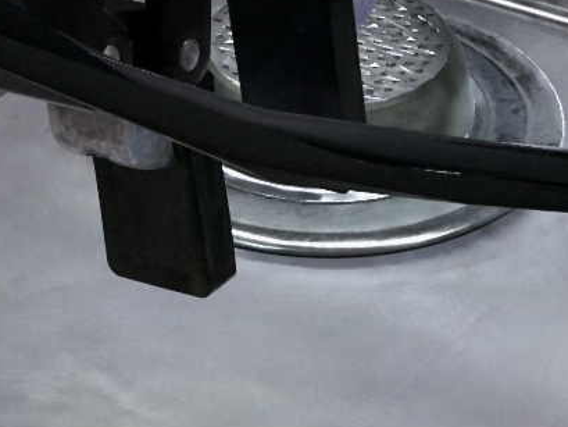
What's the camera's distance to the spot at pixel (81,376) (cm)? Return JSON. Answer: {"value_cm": 58.2}
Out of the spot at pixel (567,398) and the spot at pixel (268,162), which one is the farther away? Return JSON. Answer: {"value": "spot at pixel (567,398)"}
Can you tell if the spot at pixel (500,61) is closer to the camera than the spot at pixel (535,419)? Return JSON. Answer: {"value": false}
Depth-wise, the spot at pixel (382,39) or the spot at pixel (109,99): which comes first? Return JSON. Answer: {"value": "spot at pixel (109,99)"}
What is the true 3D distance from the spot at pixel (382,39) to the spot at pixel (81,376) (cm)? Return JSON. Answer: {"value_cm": 12.1}
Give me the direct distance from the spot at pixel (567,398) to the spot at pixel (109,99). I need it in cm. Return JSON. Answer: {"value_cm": 31.1}
